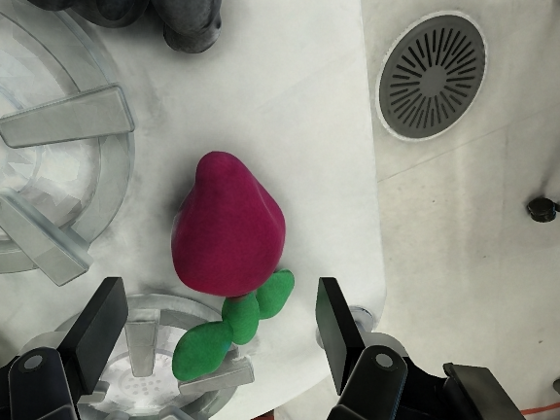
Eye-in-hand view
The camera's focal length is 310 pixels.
is the plush toy @ (209,221) further away than 0.19 m from cam
True or false?

false

Measure how far the plush toy @ (209,221) and the spot at pixel (82,375) are from each other. Give it in metres. Digits only.

0.066

Looking at this photo, what's the depth of the spot at pixel (408,87) in metres? Digits only.

0.652

Which is farther away in this picture, the spot at pixel (300,246) or the spot at pixel (292,151)?

spot at pixel (300,246)

Give me the depth of the spot at pixel (105,303). Give it in metres. Digits only.

0.104

Distance of the spot at pixel (176,70) from the lens in metres? Digits only.

0.130

Determine whether the spot at pixel (320,273) is positioned farther from the camera than the spot at pixel (82,375). True or false?

true

